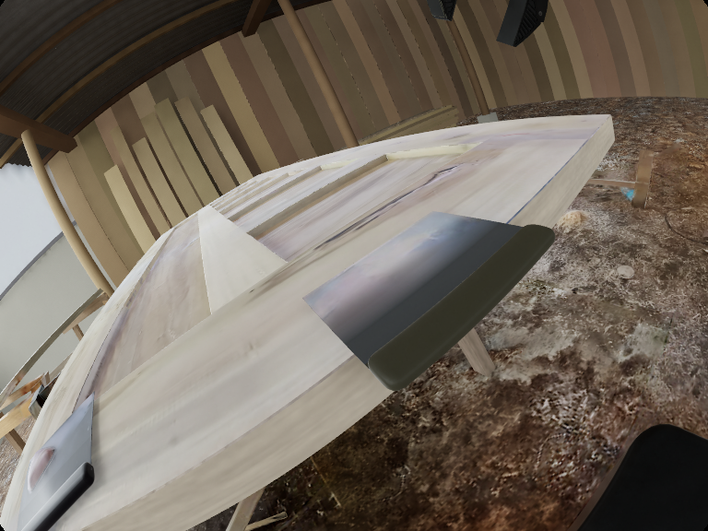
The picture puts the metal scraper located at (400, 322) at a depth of 12 centimetres.
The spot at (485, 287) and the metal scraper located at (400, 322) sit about 4 centimetres from each other.
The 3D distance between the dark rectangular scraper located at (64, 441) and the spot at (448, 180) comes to 40 centimetres.
